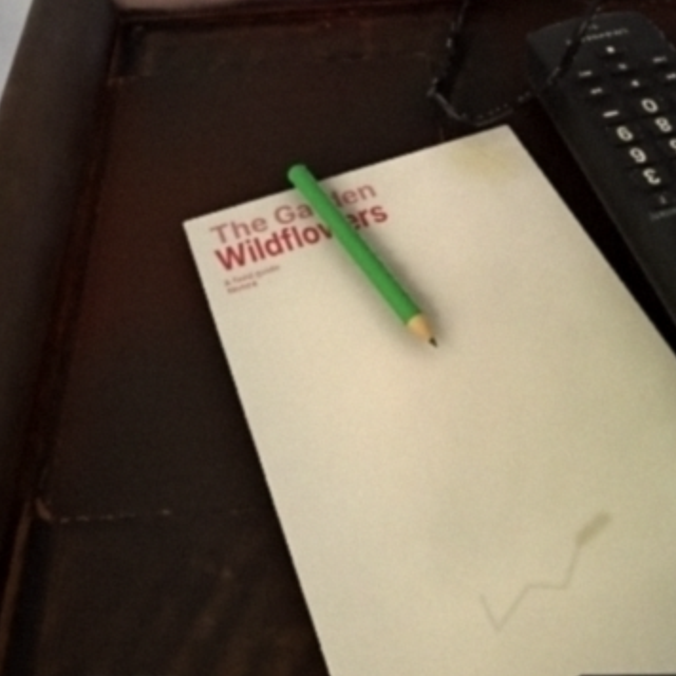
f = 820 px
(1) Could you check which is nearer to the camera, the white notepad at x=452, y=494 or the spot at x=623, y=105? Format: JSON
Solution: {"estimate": "white notepad at x=452, y=494"}
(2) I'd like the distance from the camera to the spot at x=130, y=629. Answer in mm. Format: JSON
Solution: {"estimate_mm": 216}
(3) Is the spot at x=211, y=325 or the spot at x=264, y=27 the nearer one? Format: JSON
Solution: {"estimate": "spot at x=211, y=325"}
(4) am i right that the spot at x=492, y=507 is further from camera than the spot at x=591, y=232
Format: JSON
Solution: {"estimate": false}
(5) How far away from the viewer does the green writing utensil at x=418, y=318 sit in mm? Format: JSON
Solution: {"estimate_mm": 243}
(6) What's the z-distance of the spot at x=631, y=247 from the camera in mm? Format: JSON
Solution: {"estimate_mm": 262}
